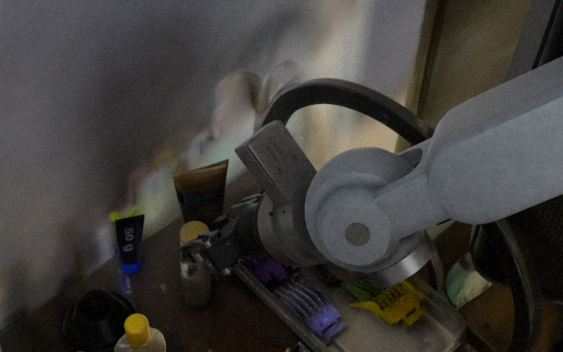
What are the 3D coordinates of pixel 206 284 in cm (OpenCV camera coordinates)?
(-8.0, 11.6, 110.1)

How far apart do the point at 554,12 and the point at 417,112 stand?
2.693 feet

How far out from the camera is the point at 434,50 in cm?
162.1

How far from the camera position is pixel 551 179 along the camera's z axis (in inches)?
28.05

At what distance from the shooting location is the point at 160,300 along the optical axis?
113.2 cm

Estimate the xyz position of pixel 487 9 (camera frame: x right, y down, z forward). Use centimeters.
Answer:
(33.6, -27.1, 168.4)

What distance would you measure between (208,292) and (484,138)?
485 millimetres

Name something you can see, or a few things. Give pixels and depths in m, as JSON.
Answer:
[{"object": "black squeeze tube", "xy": [130, 251], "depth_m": 1.122}, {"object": "lavender guide comb", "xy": [317, 325], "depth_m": 1.091}, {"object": "gold capped bottle", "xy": [190, 279], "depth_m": 1.086}, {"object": "yellow guide comb", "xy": [400, 305], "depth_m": 1.106}]

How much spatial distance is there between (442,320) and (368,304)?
8.0 centimetres

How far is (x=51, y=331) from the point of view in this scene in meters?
1.100

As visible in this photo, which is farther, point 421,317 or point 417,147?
point 421,317

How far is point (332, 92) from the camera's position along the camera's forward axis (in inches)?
41.72

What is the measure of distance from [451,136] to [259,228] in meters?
0.209

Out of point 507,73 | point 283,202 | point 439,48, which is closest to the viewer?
point 283,202

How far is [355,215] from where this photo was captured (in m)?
0.759

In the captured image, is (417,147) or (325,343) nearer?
(417,147)

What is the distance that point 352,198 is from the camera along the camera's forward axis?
75.9 centimetres

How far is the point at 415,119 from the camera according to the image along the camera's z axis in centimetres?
99.6
